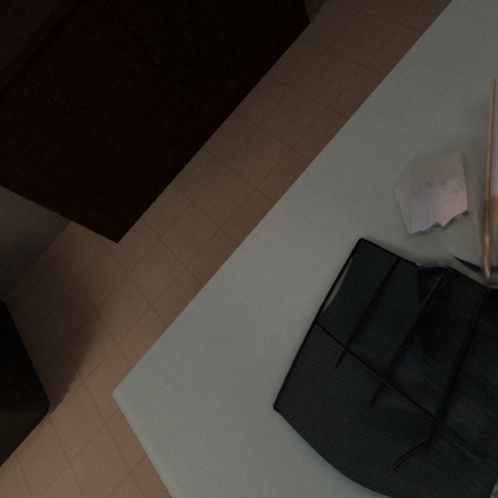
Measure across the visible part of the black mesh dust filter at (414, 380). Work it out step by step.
Actual size ≈ 31.1 cm
Endpoints: (367, 487), (462, 273)
Size in pixels = √((462 - 367)² + (487 - 273)²) = 234 px
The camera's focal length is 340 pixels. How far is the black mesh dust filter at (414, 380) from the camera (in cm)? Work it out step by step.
Depth = focal length · actual size / size in pixels = 340 · 31.1 / 234 = 45.2 cm
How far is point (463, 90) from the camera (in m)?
0.548
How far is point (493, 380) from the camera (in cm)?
41.4
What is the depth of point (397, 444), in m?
0.426
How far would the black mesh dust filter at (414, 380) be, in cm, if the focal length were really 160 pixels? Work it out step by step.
Depth = focal length · actual size / size in pixels = 160 · 31.1 / 234 = 21.3 cm
